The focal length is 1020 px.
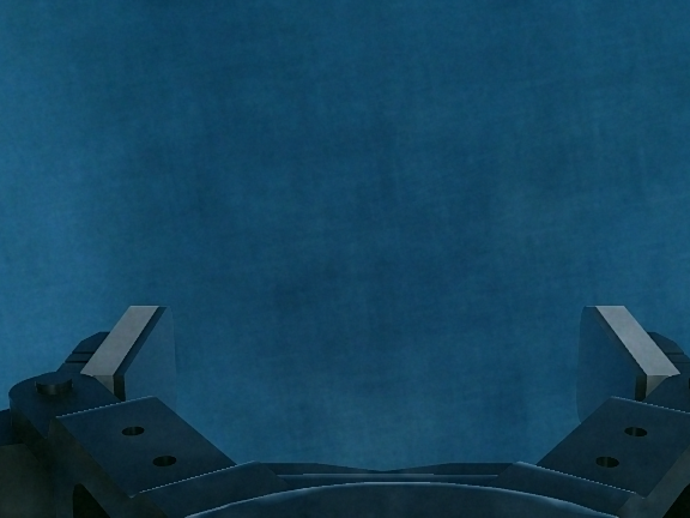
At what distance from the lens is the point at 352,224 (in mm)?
243

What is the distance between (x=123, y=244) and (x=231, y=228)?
0.026 m

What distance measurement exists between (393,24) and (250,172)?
0.156ft

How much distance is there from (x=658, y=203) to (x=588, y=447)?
14.4 centimetres

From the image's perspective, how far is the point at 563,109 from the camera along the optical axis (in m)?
0.238

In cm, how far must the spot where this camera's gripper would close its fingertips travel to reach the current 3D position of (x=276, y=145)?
7.2

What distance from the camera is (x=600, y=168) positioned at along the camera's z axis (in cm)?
24.0

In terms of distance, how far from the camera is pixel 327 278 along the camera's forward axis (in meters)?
0.245

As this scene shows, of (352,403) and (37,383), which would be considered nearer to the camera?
(37,383)

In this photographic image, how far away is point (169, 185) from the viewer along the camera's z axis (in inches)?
9.52

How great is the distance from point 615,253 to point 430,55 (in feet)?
0.211

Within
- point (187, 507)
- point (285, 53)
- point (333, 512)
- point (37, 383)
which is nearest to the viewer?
point (333, 512)

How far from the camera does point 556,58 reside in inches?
9.31

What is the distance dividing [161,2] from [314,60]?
37 mm

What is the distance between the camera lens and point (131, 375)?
6.02 inches

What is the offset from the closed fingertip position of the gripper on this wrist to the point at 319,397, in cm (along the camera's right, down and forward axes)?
(-1.2, 1.6, 6.2)

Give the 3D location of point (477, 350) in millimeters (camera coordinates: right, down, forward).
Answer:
(32, 22, 247)

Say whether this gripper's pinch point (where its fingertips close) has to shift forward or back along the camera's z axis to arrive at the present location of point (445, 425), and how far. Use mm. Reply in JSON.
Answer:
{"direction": "forward", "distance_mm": 63}

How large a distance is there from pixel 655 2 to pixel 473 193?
6.0 cm

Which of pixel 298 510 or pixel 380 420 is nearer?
pixel 298 510

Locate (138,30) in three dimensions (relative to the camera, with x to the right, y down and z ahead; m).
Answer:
(-0.048, -0.052, 0.236)

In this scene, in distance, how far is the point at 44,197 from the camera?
243 mm

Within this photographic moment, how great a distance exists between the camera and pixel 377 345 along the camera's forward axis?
24.8 cm

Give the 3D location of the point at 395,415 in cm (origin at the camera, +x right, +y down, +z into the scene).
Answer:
(1.2, 3.8, 25.0)

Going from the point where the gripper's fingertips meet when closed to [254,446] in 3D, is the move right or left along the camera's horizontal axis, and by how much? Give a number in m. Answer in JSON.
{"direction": "left", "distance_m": 0.028}

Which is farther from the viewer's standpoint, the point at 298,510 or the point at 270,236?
the point at 270,236

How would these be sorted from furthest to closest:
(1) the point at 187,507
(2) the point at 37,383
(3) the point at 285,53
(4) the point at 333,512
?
(3) the point at 285,53
(2) the point at 37,383
(1) the point at 187,507
(4) the point at 333,512
